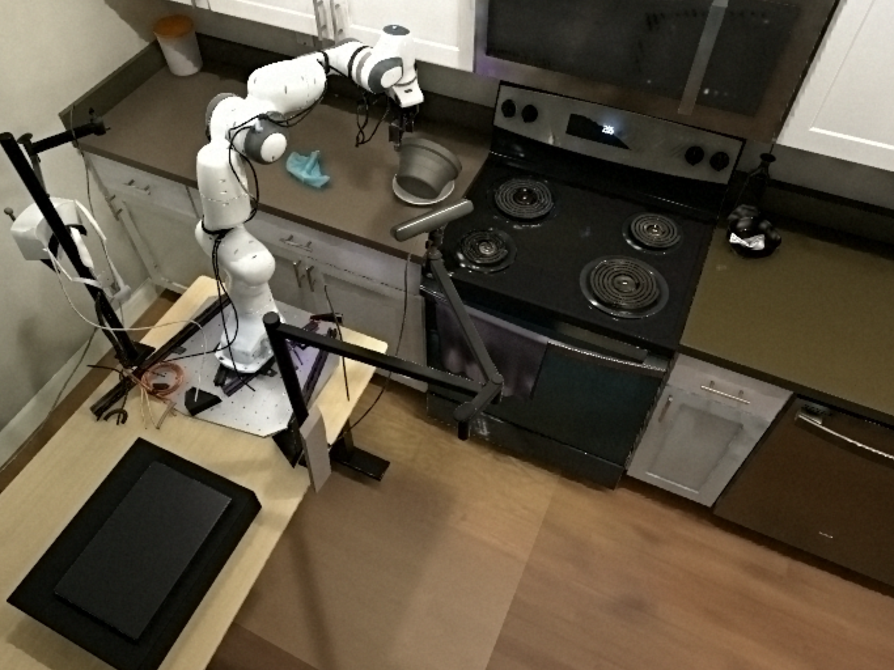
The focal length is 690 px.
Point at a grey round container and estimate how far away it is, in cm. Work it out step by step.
Pixel: (423, 176)
Opposite edges: (397, 155), (450, 181)
Size in the image = sqrt((450 - 397)**2 + (181 - 155)**2) = 59 px
Actual size ~ 18.3 cm
Distance = focal length * actual size / size in the image = 690 * 18.3 / 59 = 214.0 cm
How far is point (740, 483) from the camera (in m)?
2.192
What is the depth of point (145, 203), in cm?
262.7
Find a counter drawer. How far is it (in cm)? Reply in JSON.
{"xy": [354, 261], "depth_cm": 227.8}
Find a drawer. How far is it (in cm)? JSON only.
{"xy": [753, 390], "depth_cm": 186.8}
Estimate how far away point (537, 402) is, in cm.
233.2
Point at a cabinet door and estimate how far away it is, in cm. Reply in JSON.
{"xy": [687, 450], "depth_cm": 220.9}
